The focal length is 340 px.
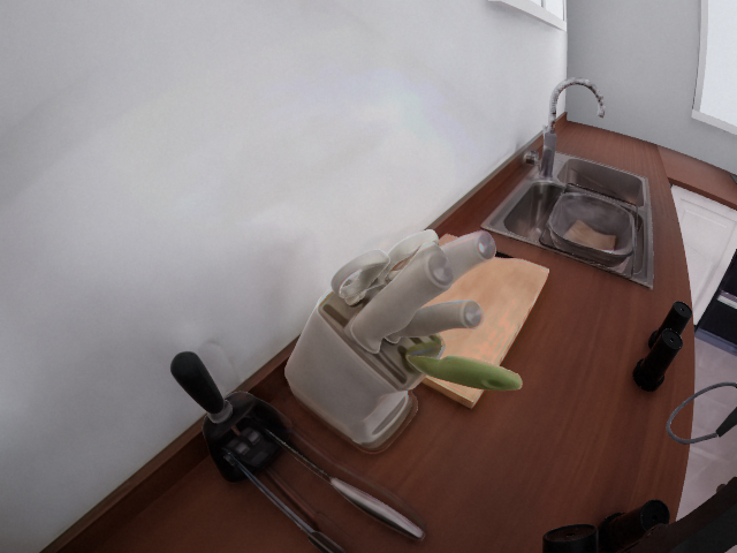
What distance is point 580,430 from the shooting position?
368 millimetres

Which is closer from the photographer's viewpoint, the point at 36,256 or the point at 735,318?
the point at 36,256

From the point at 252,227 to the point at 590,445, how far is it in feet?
1.668

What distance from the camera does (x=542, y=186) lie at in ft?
3.233

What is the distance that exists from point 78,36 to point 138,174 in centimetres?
14.3

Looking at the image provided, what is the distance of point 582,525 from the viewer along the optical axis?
0.165 meters

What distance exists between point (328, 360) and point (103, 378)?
0.246 m

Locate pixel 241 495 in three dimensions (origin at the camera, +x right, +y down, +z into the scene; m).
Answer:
(-0.161, 0.277, 0.352)

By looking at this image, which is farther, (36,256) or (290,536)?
(290,536)

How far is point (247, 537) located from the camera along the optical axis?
0.307 m

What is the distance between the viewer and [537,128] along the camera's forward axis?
4.036 ft

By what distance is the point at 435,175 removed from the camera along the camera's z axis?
2.200 ft

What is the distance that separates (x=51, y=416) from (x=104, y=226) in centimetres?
21.0

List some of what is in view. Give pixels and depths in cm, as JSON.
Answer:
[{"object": "grey basin", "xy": [618, 220], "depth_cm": 81.6}, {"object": "silver handled utensil", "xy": [403, 524], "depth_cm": 28.8}, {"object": "steel tap", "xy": [548, 144], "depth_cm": 93.6}]

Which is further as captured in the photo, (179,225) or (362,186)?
(362,186)

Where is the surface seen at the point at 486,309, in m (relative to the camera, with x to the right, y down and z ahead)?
(0.194, 0.054, 0.540)

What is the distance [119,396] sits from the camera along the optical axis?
0.955 feet

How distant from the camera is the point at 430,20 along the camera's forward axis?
0.488 meters
